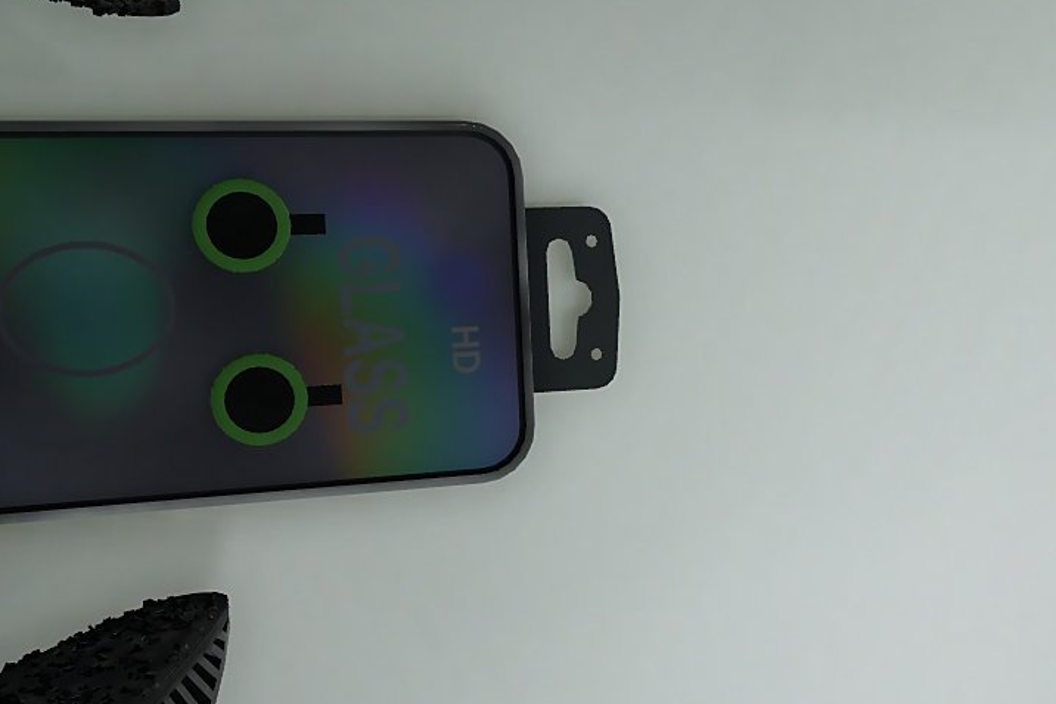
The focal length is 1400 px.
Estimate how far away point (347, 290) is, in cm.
20.6
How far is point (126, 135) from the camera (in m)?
0.20
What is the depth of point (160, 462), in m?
0.20
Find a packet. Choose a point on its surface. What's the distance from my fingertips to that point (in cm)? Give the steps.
Where the fingertips would meet: pixel (214, 305), depth ~ 20.2 cm
Packet: pixel (255, 374), depth ~ 20.1 cm
Forward = object depth - fingertip depth = 20.1 - 20.2 = -0.1 cm
Right of the fingertips ~ 0.6 cm
Down from the fingertips ~ 1.0 cm
Total distance = sqrt(forward**2 + right**2 + down**2) = sqrt((-0.1)**2 + 0.6**2 + 1.0**2) = 1.2 cm
